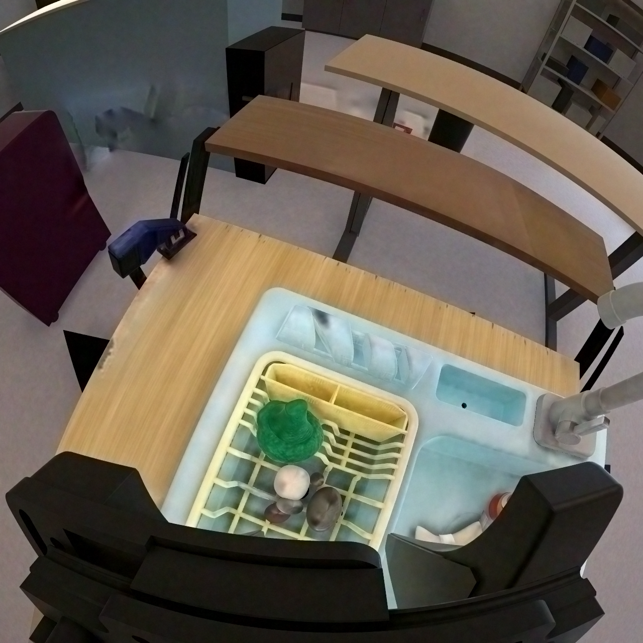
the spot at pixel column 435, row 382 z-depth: 10 inches
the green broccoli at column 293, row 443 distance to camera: 8 inches
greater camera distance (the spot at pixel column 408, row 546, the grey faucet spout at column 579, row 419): The grey faucet spout at column 579, row 419
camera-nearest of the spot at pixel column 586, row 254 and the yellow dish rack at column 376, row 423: The yellow dish rack at column 376, row 423
